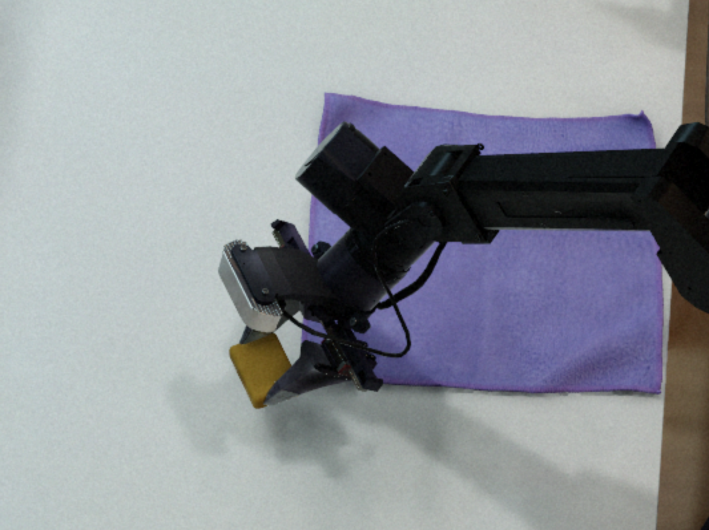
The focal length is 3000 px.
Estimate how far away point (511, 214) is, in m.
2.21
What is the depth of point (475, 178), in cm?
220.8
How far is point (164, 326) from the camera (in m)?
2.48
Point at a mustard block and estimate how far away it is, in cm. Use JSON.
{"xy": [264, 360], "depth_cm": 239.4}
